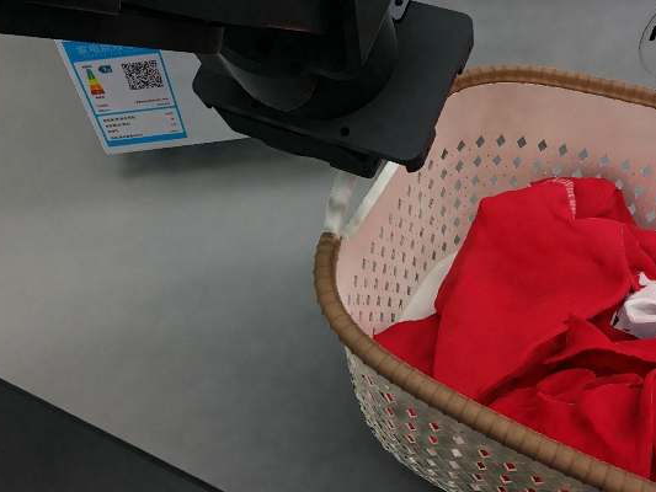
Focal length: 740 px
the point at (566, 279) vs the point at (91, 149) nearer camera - The point at (566, 279).
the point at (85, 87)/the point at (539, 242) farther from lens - The point at (85, 87).
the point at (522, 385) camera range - 43 cm.
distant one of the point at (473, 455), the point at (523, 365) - The point at (523, 365).
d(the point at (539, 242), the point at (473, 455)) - 15 cm.
